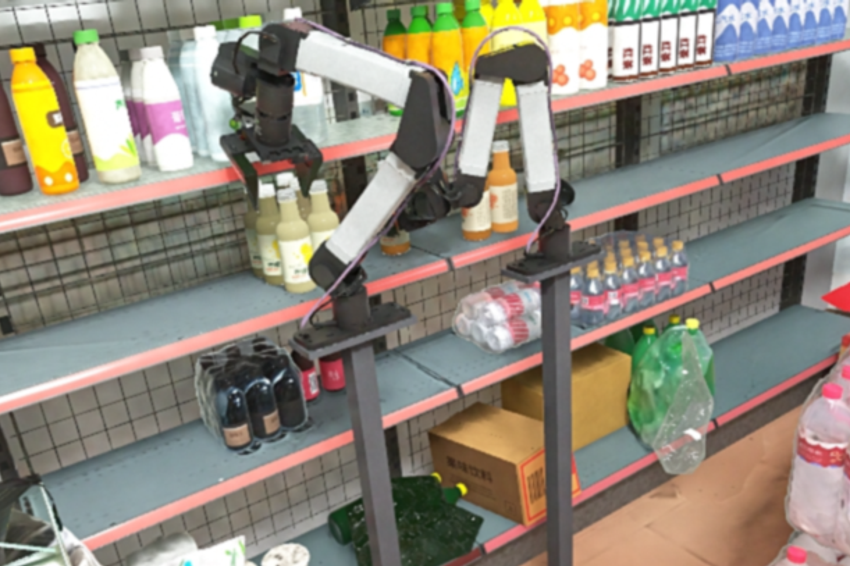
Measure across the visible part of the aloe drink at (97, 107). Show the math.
True size: about 7.0 cm
Endpoints: (80, 112), (125, 101)
Apparent size = sqrt((125 - 80)^2 + (112 - 101)^2) = 46 px
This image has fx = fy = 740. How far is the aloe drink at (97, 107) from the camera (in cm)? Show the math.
Distance from the camera = focal length * true size / apparent size = 740 * 7.0 / 46 = 112.6 cm
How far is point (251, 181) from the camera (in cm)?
116.0
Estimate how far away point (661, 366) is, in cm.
207.4
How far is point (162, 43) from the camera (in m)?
1.469
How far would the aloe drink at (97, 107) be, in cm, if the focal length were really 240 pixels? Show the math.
Distance from the camera = focal length * true size / apparent size = 240 * 7.0 / 46 = 36.5 cm
